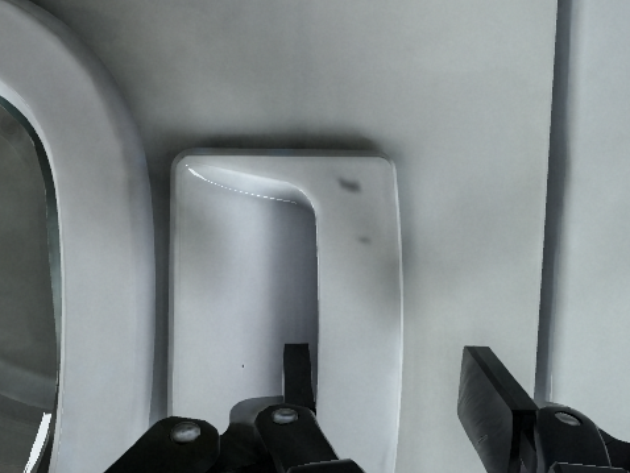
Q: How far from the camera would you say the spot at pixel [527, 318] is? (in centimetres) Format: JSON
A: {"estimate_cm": 19.2}
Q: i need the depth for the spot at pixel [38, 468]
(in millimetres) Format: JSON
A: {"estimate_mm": 182}
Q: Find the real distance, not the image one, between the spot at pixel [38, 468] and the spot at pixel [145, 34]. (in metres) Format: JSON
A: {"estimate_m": 0.135}
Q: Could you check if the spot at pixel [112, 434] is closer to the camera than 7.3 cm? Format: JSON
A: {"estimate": false}
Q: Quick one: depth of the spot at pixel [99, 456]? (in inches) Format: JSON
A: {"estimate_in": 6.7}
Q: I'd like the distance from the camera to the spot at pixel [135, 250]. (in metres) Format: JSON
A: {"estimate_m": 0.168}
